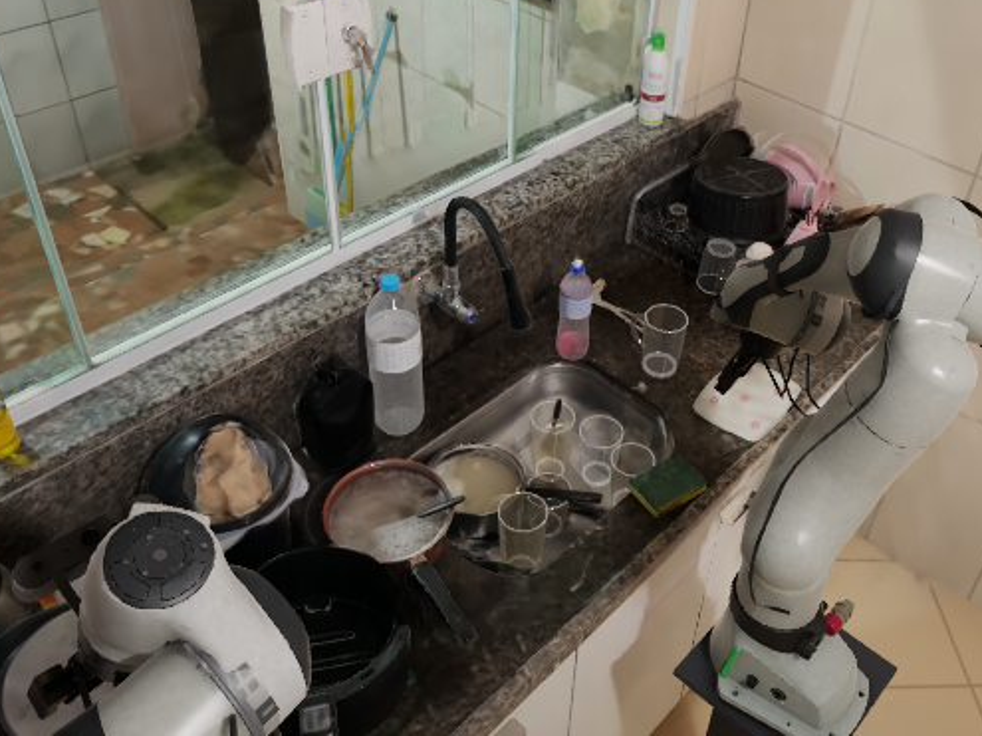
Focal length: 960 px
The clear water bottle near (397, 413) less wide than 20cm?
yes
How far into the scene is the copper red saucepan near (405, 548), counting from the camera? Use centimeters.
142
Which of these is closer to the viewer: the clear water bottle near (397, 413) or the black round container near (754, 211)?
clear water bottle
